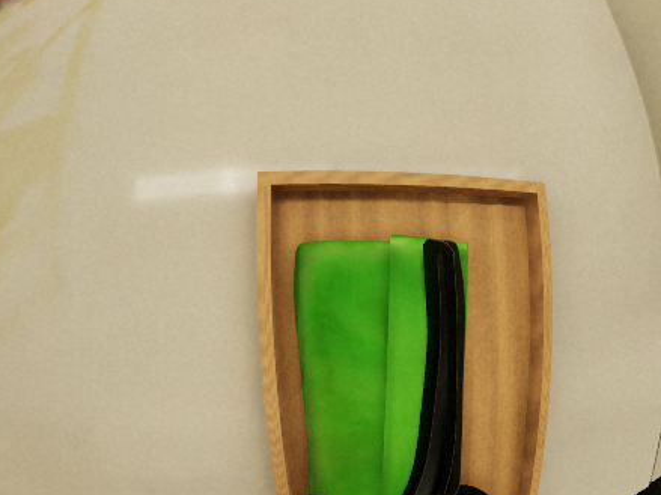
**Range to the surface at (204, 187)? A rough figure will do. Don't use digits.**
Nine inches

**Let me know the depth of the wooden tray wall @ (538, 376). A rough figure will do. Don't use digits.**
Eight inches

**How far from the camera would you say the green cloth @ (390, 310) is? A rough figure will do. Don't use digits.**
Eight inches

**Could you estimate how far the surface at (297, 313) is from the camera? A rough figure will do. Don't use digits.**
Eight inches

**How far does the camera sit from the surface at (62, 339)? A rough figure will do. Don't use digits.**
Eight inches

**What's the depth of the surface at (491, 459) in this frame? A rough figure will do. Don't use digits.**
Eight inches

